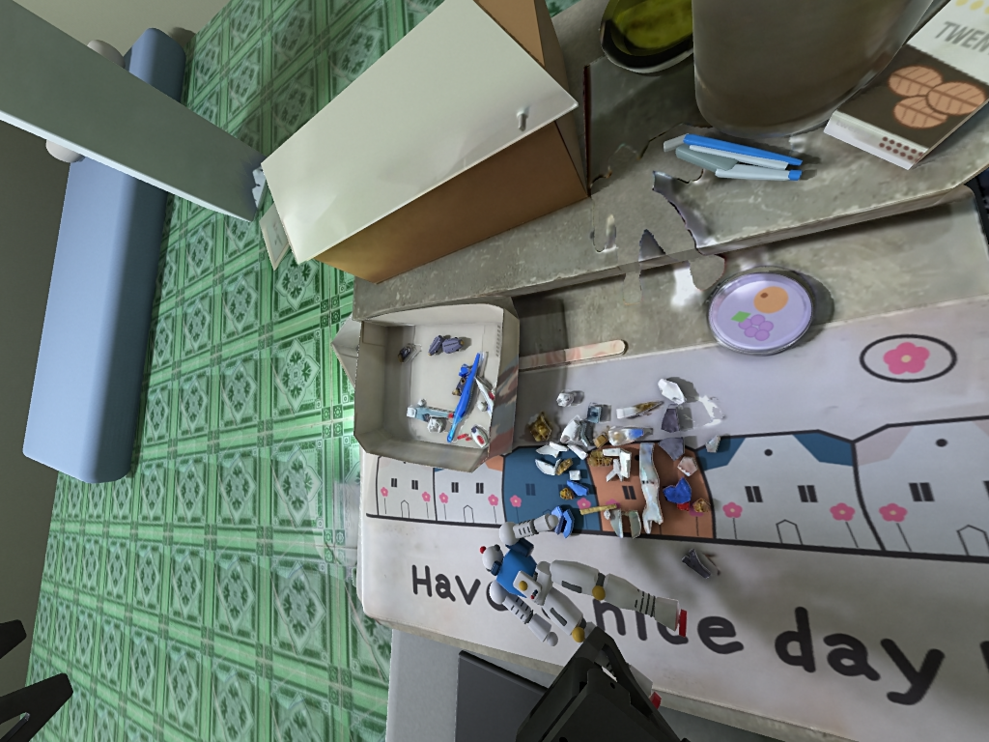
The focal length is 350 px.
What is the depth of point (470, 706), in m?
0.419
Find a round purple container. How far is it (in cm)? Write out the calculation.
Position in the image: (777, 299)
Edge pixels: (761, 271), (761, 354)
Span in the image = 354 − 271 = 83 px
Physical span ≈ 6.9 cm
Distance = focal length × physical span / span in the image = 350 × 6.9 / 83 = 29.1 cm
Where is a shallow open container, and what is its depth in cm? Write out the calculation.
Position in the image: (413, 443)
Edge pixels: (429, 466), (442, 306)
Span in the image = √((442 − 429)² + (466 − 306)²) = 161 px
Physical span ≈ 18.1 cm
Distance = focal length × physical span / span in the image = 350 × 18.1 / 161 = 39.3 cm
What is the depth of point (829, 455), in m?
0.260
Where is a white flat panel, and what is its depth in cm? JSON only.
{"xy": [331, 184], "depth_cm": 37.1}
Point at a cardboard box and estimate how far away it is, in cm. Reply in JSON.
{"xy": [459, 201], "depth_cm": 32.4}
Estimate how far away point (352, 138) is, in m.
0.361
